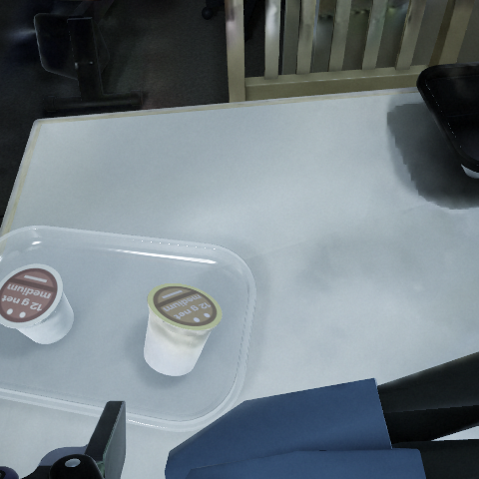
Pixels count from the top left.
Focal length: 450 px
Is the cup at (170, 322) at a distance of less than 10 inches from the tips of the gripper fingers? (yes/no) Yes.
What's the left-right and up-down distance between where the gripper is pointing and the spot at pixel (49, 207) (inches)? Digits only. Use signs: + is right and up. [-5.8, 2.9]
how far is the hand from the spot at pixel (263, 289) at the finger tips
[inches] Digits only. 7.4
Figure out the three-component gripper-frame offset to the spot at pixel (370, 203). [inches] Digits only. Positive means right and up and forward. [5.6, 3.1, 8.9]
